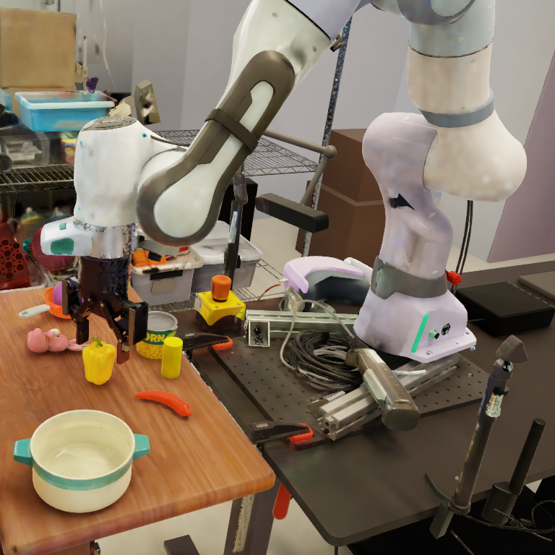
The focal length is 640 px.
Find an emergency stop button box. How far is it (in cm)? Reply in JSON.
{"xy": [218, 302], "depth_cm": 123.5}
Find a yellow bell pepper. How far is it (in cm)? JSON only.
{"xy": [100, 353], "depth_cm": 95.1}
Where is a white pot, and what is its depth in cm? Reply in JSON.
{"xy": [68, 467], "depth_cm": 81.3}
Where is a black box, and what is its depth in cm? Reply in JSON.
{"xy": [512, 316], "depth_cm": 131.9}
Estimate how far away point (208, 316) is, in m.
1.22
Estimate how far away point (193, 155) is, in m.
0.74
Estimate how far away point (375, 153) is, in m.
1.04
